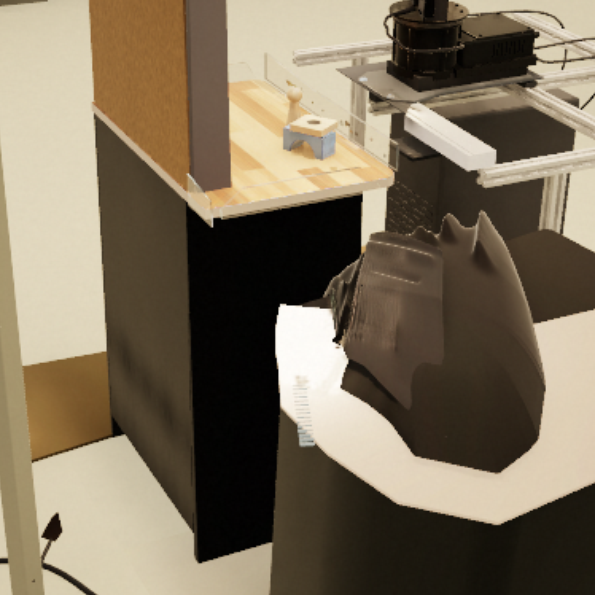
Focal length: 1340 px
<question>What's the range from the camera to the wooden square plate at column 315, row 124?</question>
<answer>1.65 m from the camera.</answer>
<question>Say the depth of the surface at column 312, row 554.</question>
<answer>About 1.40 m.</answer>
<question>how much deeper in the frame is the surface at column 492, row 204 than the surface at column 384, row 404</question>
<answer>Looks like 0.87 m.</answer>
